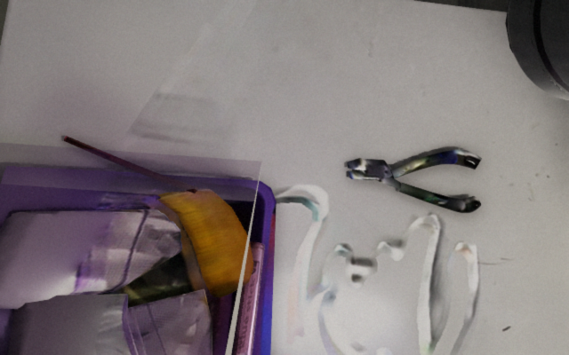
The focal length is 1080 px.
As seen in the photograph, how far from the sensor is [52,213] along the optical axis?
82.6 cm

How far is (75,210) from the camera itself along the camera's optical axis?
2.758 feet

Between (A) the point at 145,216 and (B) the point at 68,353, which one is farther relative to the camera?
(A) the point at 145,216

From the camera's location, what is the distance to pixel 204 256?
2.719ft

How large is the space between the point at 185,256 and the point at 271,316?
8.1 centimetres

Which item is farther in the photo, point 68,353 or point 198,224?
point 198,224

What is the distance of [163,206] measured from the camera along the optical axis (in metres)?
0.85

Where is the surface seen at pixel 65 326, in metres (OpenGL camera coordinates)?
(-0.160, -0.109, -0.790)

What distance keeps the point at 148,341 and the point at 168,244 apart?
0.08 meters

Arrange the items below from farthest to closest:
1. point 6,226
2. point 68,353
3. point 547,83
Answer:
1. point 6,226
2. point 68,353
3. point 547,83

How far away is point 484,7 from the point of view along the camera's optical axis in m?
1.38

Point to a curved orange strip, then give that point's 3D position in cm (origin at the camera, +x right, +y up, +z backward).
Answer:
(221, 252), at (-4.8, -5.7, -82.3)

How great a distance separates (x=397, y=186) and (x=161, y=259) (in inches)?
7.83

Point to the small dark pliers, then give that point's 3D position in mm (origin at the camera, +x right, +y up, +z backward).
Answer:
(373, 166), at (72, 9, -873)

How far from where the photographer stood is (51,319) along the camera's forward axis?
2.605 feet

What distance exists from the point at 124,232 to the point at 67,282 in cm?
5.7

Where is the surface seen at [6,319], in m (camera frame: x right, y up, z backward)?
(-0.208, -0.106, -0.810)

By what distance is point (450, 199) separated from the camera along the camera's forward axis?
0.87 meters

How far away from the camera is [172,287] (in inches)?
32.54
